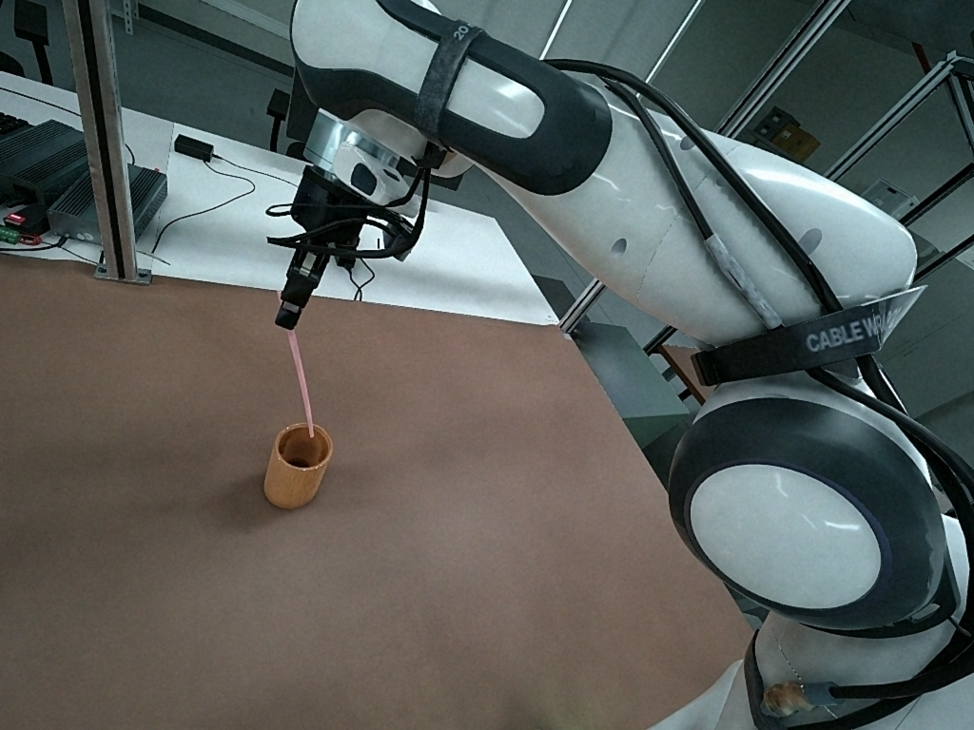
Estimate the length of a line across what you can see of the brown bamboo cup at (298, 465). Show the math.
Actual size ≈ 8.2 cm
Edges: (271, 454), (322, 476)
Apparent size = √((322 − 271)² + (476 − 454)²) = 56 px
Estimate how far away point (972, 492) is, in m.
0.155
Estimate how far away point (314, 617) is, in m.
0.568
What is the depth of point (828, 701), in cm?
21.1
